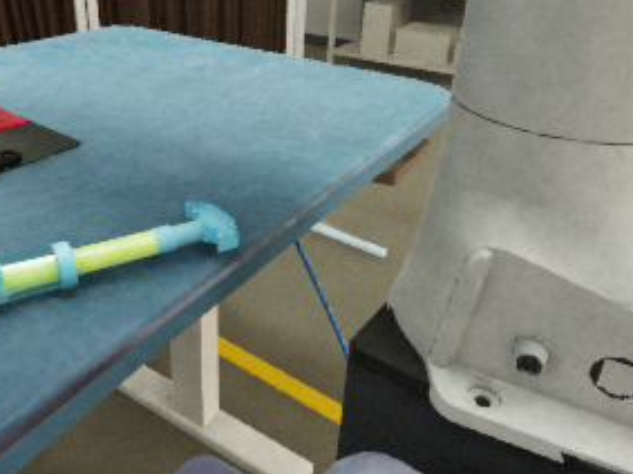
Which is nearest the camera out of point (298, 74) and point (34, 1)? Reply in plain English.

Between point (34, 1) and point (298, 74), the nearer to the camera turns out to be point (298, 74).

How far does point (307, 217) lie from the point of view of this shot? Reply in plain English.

From the lens, point (307, 217) is about 0.497 m away.

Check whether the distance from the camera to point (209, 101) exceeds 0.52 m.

yes

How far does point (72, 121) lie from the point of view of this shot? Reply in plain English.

Measured from the camera, point (72, 121) is 0.624 m away.

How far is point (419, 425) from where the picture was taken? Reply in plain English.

Point (419, 425) appears at a camera distance of 0.354 m.

